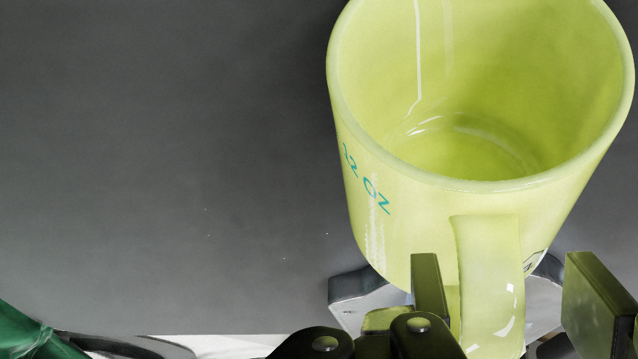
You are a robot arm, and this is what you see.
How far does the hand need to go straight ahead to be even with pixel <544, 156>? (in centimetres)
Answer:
9.0 centimeters
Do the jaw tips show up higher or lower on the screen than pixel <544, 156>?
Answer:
Lower
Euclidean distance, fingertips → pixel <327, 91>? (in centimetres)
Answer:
12.5 centimeters
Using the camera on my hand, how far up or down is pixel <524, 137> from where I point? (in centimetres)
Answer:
2.0 centimeters up
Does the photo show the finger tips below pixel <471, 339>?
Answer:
No
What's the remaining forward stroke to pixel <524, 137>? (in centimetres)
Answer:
10.0 centimeters
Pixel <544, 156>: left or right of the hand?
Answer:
Right
